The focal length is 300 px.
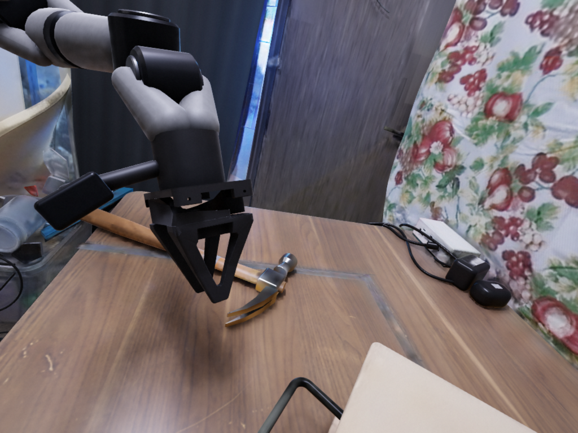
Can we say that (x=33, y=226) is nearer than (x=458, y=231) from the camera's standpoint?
No

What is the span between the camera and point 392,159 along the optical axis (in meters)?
1.964

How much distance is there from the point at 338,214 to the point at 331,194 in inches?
6.69

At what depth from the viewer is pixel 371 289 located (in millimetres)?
513

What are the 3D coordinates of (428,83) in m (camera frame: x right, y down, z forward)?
(0.366, -0.349, 0.797)

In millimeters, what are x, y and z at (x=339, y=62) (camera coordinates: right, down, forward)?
(276, -843, 1654)

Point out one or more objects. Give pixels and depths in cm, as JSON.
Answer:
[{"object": "black power adapter", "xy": [472, 269], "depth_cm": 55.3}, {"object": "drawer", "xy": [276, 412], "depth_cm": 24.6}, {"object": "hammer", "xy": [276, 284], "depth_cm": 43.1}]

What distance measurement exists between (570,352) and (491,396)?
20.5 cm

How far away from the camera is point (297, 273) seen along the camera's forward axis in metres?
0.506

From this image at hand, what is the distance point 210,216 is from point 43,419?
221 mm

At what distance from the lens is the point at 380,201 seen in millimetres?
2100

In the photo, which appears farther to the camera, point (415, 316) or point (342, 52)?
point (342, 52)

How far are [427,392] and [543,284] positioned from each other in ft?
1.421

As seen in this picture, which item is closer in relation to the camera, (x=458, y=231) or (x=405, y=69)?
(x=458, y=231)

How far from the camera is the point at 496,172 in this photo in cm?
62.8

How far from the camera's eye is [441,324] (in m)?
0.473

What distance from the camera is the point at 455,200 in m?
0.740

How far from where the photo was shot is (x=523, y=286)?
1.790 feet
